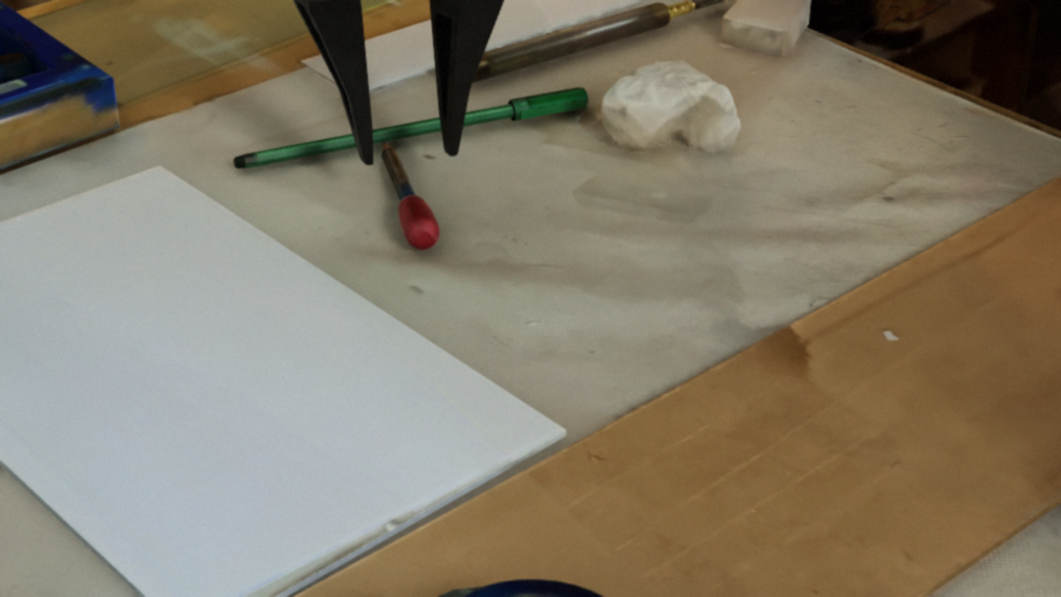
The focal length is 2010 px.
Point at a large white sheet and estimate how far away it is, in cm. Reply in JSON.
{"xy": [246, 392], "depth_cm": 73.7}
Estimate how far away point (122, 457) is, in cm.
70.2
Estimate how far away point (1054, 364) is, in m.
0.76
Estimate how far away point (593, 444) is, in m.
0.71
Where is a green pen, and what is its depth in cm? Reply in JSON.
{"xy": [346, 139], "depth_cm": 89.9}
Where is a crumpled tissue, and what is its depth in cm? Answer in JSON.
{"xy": [688, 104], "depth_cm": 89.4}
